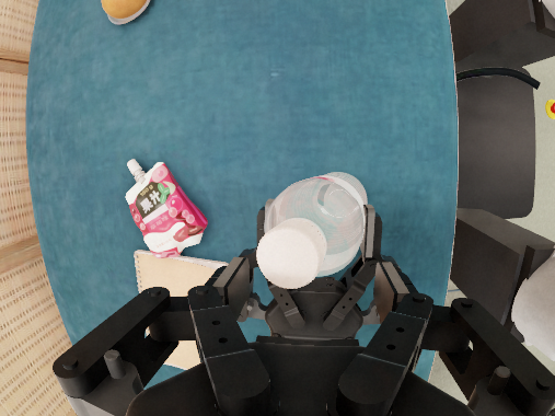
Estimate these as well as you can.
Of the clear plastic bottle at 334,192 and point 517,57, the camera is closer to the clear plastic bottle at 334,192.
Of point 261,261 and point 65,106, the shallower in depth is point 261,261.
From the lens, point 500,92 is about 758 mm away.
